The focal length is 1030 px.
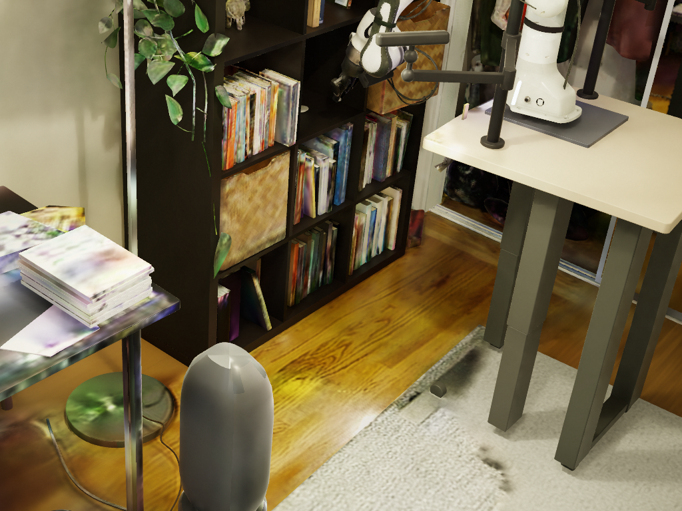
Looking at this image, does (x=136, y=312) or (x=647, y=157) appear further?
(x=647, y=157)

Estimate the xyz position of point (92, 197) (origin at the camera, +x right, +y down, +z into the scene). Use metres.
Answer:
(-0.775, -0.180, 3.222)

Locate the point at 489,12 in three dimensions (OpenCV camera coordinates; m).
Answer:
(0.591, -0.966, 4.102)

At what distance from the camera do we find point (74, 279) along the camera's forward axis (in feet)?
7.804

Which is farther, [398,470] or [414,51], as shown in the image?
[398,470]

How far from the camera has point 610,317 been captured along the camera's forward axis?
9.245 ft

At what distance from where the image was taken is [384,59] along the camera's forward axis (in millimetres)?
2983

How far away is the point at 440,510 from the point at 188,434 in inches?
36.52

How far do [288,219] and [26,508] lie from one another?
47.49 inches

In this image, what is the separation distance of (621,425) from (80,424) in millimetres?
1713

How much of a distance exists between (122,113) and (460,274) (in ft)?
5.082

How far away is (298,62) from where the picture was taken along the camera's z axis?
10.245 feet

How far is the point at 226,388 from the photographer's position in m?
2.264

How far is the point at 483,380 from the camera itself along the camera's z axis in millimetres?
3494

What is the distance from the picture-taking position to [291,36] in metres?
3.048

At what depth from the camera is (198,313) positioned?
129.07 inches

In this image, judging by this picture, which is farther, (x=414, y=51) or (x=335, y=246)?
(x=335, y=246)
